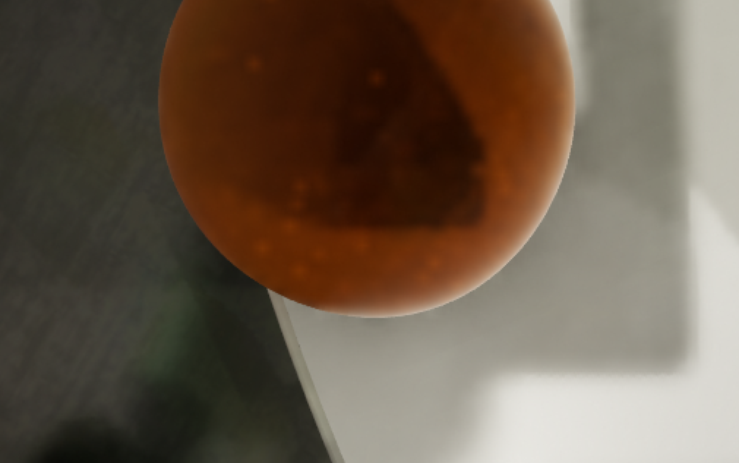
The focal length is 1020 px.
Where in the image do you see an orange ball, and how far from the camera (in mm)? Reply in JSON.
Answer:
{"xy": [403, 94], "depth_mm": 142}

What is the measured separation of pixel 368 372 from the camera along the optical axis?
0.705ft

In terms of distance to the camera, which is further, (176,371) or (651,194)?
(176,371)

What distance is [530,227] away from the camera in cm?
16.7

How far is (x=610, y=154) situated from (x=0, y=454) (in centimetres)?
85.7

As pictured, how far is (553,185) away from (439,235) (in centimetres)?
2.6

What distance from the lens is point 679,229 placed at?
21.5cm

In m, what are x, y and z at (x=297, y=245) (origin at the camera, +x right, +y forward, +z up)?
(-0.011, 0.152, -0.002)

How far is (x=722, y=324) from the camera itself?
0.214m

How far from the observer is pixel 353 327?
21.5 centimetres

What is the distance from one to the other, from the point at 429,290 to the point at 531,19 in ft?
0.148

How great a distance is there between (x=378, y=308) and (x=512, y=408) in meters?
0.063

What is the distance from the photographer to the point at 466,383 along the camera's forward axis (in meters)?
0.215

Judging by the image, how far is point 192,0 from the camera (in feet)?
0.525

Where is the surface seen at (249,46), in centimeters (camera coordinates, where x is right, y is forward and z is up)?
(-1.7, 14.6, 2.7)

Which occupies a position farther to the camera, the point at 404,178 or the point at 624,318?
the point at 624,318

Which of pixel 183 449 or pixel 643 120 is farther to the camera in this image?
pixel 183 449

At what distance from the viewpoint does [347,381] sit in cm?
21.5
